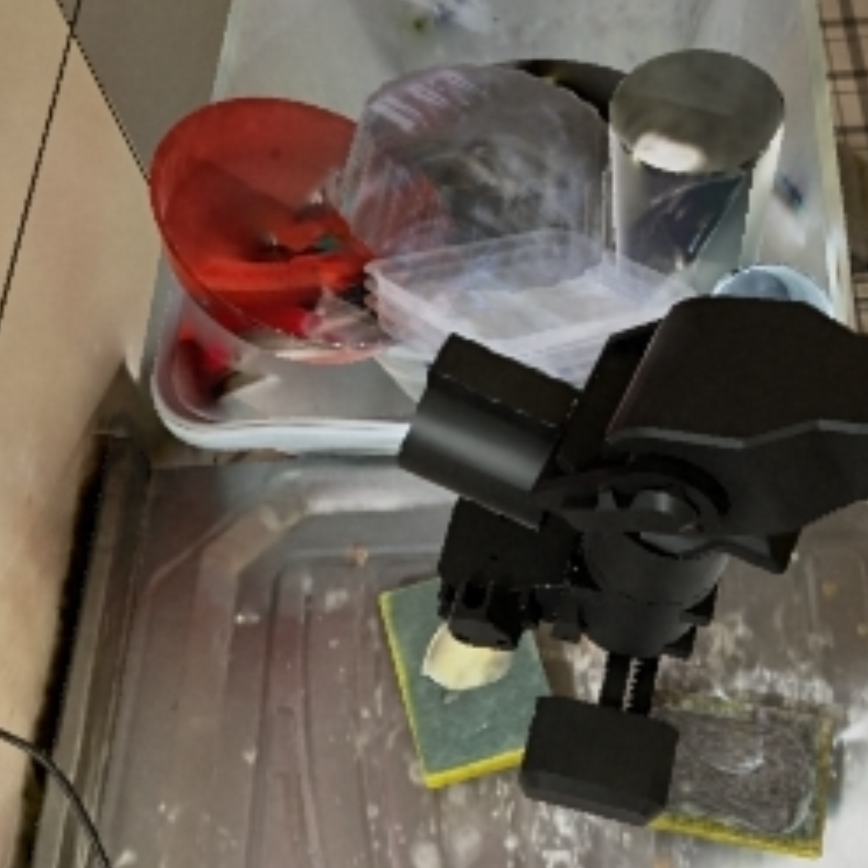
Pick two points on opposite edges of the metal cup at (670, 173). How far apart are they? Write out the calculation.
Real span ~ 8.6 cm
Edge pixels: (613, 173), (773, 173)
Span in the image = 773 - 613 = 160 px
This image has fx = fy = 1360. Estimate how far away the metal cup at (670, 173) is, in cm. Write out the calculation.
Distance from the camera = focal length * real span / span in the image = 1360 * 8.6 / 160 = 73.1 cm
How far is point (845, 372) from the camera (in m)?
0.408
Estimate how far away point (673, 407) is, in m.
0.424
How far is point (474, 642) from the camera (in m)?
0.570
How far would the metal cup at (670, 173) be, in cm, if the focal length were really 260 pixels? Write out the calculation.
Distance from the camera = focal length * real span / span in the image = 260 * 8.6 / 160 = 14.0 cm
